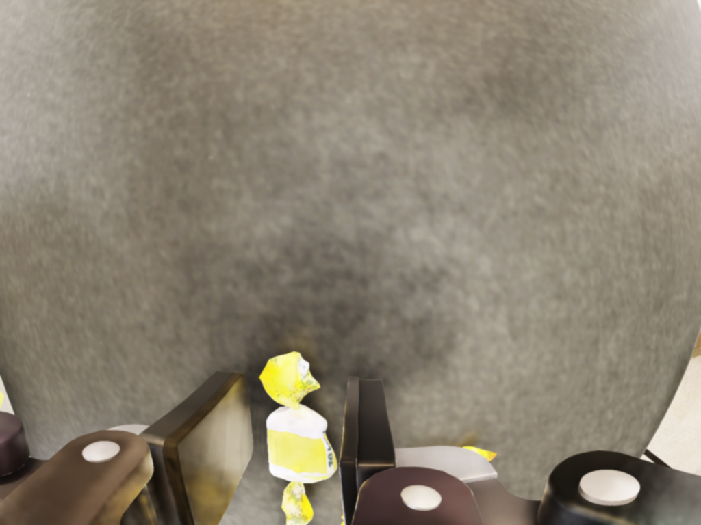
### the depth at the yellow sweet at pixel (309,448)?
Roughly 7.6 cm.

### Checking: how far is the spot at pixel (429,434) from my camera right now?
Roughly 8.7 cm.

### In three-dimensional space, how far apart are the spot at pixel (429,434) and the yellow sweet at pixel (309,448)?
Roughly 3.2 cm.

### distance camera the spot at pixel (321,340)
Roughly 8.5 cm.

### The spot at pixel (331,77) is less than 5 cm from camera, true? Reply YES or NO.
NO.

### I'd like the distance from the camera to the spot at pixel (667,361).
Roughly 8.8 cm.

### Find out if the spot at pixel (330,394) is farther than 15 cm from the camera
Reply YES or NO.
NO.

